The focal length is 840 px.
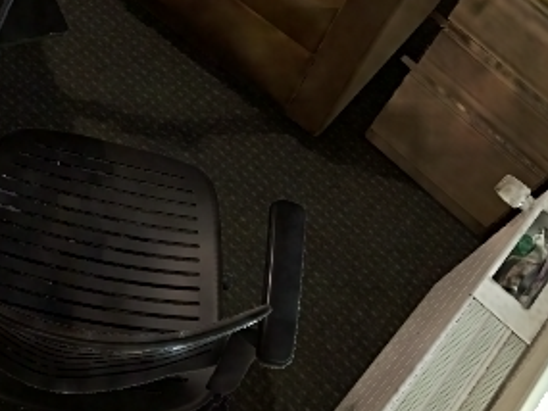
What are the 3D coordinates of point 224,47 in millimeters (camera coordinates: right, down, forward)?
(-125, -397, 2088)

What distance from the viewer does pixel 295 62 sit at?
1.984 m

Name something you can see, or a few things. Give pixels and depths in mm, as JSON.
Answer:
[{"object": "black chair", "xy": [24, 340], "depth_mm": 1073}, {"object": "white radiator knob", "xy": [514, 198], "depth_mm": 1550}]

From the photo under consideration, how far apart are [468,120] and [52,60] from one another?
103.1cm

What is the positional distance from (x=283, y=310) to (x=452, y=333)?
13.28 inches

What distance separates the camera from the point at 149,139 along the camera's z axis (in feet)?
6.782

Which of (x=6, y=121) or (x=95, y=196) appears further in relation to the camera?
(x=6, y=121)

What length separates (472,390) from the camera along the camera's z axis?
4.292ft

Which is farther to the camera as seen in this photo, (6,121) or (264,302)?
(6,121)

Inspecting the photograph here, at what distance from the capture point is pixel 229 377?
1.267 m

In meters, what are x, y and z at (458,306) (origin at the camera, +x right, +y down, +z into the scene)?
(0.299, 0.164, 1.388)

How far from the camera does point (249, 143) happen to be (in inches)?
84.71

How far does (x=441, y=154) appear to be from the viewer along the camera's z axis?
2090 millimetres

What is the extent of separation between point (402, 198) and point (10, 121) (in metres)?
1.009

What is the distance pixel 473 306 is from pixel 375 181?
862 mm

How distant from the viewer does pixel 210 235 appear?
143.9cm

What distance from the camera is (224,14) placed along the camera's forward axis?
2014mm

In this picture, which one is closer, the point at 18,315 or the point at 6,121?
the point at 18,315
